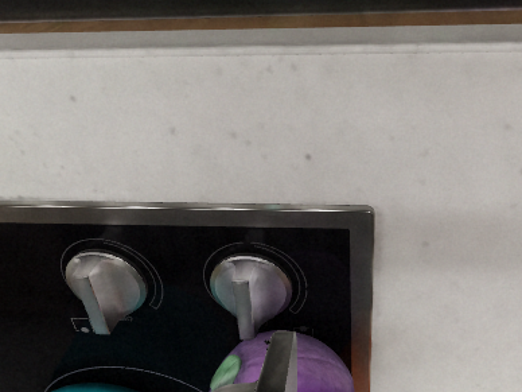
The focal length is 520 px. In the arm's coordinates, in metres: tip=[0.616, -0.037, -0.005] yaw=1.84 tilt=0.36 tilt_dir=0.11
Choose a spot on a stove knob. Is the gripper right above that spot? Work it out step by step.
Stove knob: pixel (250, 299)
Where the gripper would land: (416, 209)
Offset right in the picture ≈ -0.074 m
Offset up in the picture ≈ -0.037 m
Picture right, in the arm's axes = (cos(yaw), sin(yaw)) = (cos(1.84), sin(1.84)) = (-0.266, 0.964)
Picture up, in the arm's axes = (-sin(yaw), cos(yaw)) = (-0.964, -0.266)
Move = offset right × picture right + offset up × picture up = -0.074 × (-0.266, 0.964) + (-0.037) × (-0.964, -0.266) = (0.055, -0.061) m
Target = tip + move = (0.616, -0.037) + (0.055, -0.061) = (0.671, -0.098) m
Distance to move = √(0.055² + (-0.061)²) = 0.082 m
Lined up (within 0.02 m)? 0.082 ≥ 0.02, so no
